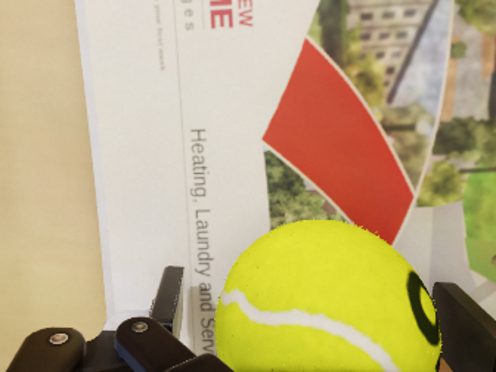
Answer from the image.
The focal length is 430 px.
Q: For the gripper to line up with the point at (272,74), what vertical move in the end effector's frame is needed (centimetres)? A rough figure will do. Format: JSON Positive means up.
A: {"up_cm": 8}
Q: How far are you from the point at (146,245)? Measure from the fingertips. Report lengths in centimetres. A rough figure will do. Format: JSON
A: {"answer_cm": 6}
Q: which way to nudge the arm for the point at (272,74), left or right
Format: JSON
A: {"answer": "left"}
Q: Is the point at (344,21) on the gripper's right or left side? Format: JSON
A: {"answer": "right"}
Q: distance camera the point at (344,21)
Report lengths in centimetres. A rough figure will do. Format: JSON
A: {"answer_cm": 15}
